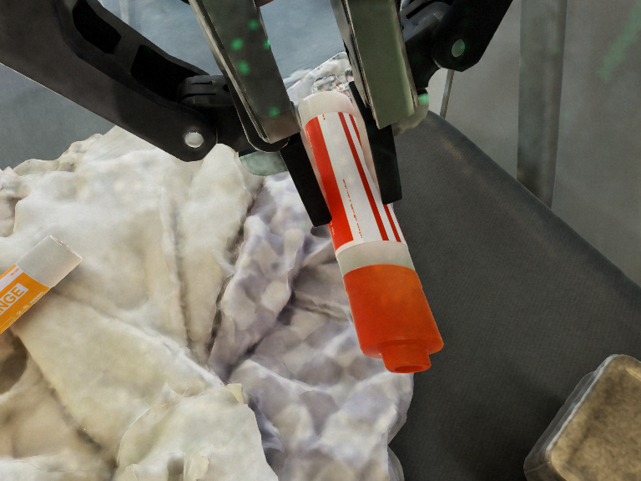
Prompt: More than 790 mm between the camera and point 58,98? Format: JSON
Response: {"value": true}

Prompt: For this image, is the orange marker at 48,273 less than 75 mm away from the camera? Format: JSON
Response: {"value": false}

Prompt: Checking: how far is point 69,280 from my camera right now, in millimeters? Format: JSON
Response: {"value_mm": 185}

Prompt: Looking at this photo, would you say point 155,114 is nearer to the camera than point 11,184? Format: JSON
Response: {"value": true}

Prompt: Of point 605,280 and point 340,206, which one is farther from the camera? Format: JSON
Response: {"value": "point 605,280"}

